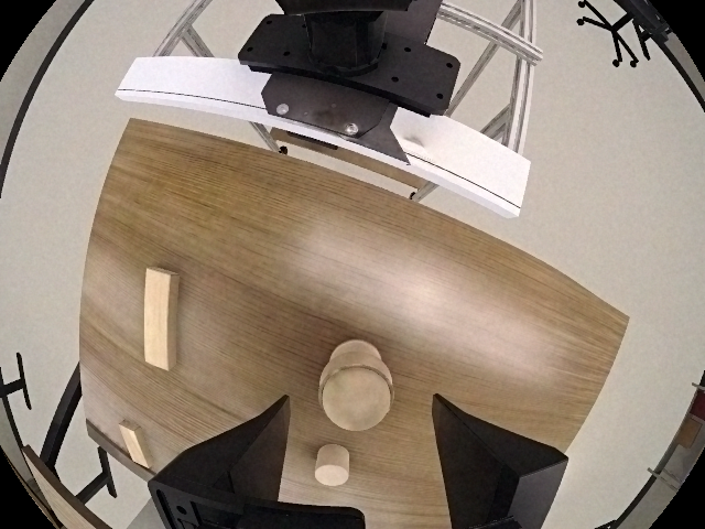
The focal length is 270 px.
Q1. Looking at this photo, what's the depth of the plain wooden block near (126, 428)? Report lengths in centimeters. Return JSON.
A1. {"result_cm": 20.1}

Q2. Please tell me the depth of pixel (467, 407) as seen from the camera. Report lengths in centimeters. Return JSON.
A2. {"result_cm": 21.1}

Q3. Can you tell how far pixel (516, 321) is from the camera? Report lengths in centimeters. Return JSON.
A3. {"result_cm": 20.8}

